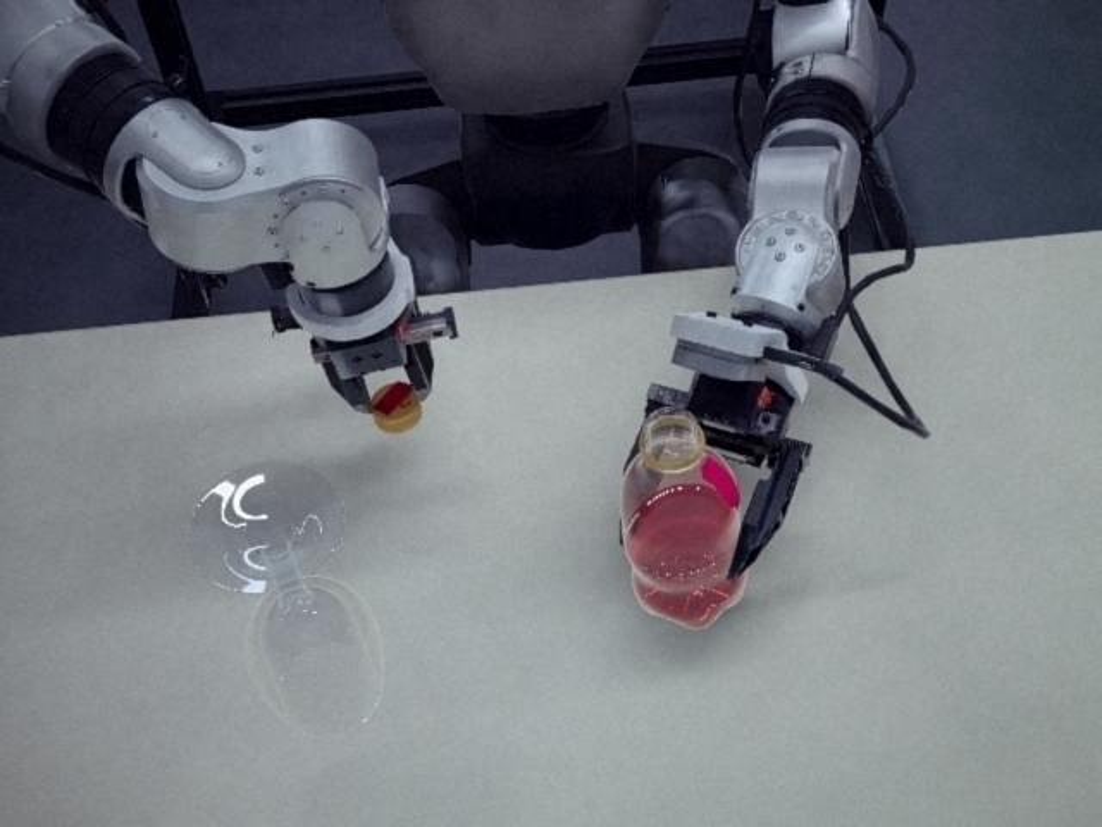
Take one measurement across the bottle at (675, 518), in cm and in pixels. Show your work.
Real span: about 5.9 cm
Edges: (621, 523), (738, 513)
Apparent span = sqrt((738 - 621)^2 + (523 - 513)^2) = 117 px
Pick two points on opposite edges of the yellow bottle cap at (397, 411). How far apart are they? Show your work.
Real span: about 3.0 cm
Edges: (388, 384), (404, 432)
Apparent span = sqrt((404 - 388)^2 + (432 - 384)^2) = 51 px
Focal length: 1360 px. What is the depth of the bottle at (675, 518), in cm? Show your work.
Distance from the camera = focal length * real span / apparent span = 1360 * 5.9 / 117 = 68.6 cm
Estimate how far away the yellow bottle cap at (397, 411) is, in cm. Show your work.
Distance from the camera = focal length * real span / apparent span = 1360 * 3.0 / 51 = 80.0 cm
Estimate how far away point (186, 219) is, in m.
0.610
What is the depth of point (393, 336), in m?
0.702
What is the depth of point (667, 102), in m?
2.135
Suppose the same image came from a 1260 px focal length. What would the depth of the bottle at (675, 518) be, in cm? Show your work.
Distance from the camera = focal length * real span / apparent span = 1260 * 5.9 / 117 = 63.5 cm
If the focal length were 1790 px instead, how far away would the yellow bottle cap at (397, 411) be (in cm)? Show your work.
Distance from the camera = focal length * real span / apparent span = 1790 * 3.0 / 51 = 105.3 cm
